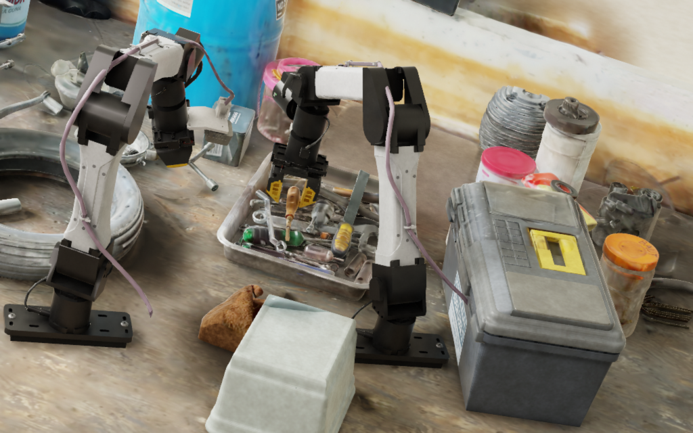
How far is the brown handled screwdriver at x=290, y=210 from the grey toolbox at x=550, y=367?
2 ft
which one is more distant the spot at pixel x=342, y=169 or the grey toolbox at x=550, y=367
the spot at pixel x=342, y=169
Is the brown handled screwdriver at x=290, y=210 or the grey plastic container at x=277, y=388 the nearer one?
the grey plastic container
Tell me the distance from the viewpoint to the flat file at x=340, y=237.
10 ft
